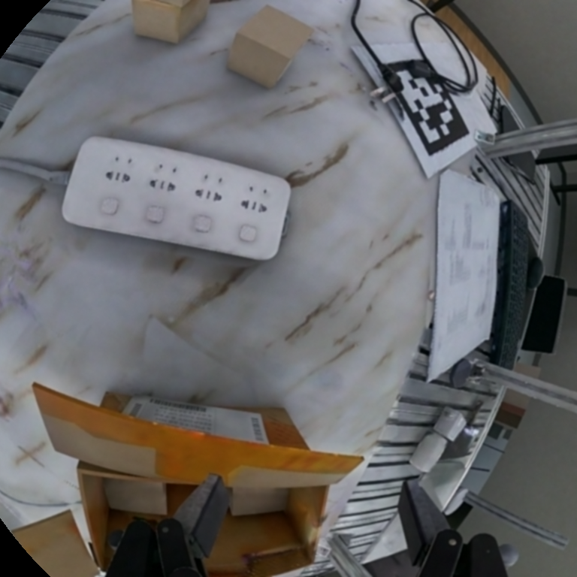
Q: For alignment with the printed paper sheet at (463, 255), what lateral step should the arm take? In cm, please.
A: Right 22.4 centimeters
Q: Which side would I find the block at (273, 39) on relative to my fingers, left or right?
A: Left
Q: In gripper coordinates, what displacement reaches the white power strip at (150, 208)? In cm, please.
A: Left 13.6 centimeters, up 14.5 centimeters, forward 9.5 centimeters
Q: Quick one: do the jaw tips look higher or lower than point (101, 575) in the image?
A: Higher
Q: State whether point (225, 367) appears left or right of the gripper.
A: Left
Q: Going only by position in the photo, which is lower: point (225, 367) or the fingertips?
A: The fingertips
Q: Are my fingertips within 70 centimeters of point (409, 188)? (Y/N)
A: Y
